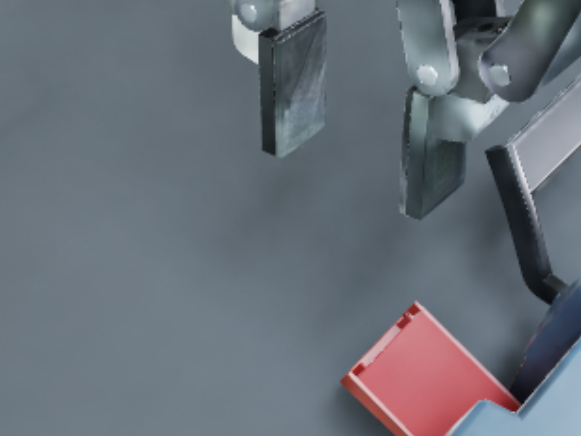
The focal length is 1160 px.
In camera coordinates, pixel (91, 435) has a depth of 36.9 cm.
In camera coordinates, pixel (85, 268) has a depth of 40.6 cm.
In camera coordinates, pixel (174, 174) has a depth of 43.6 cm.
